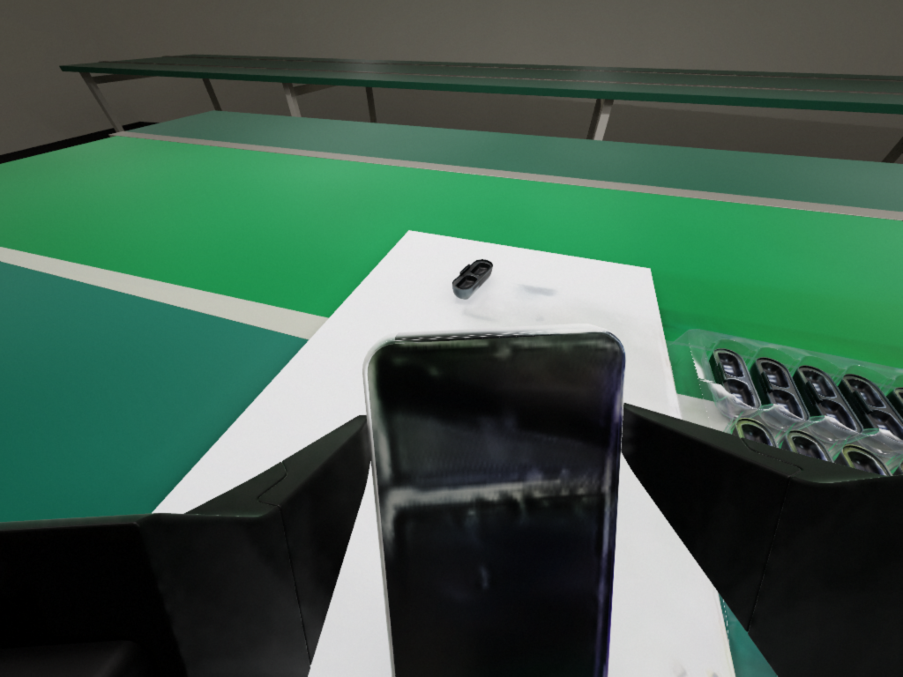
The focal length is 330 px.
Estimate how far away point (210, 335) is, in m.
0.33
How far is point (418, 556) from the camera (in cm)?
10.5
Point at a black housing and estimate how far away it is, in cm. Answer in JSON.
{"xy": [481, 272], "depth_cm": 37.1}
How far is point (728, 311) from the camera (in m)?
0.36
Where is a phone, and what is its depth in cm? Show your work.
Pixel: (446, 457)
Opposite edges: (374, 500), (617, 500)
Apparent span = 617 - 374 = 243 px
Physical span ≈ 7.8 cm
Distance from the camera = focal length * physical span / apparent span = 330 * 7.8 / 243 = 10.6 cm
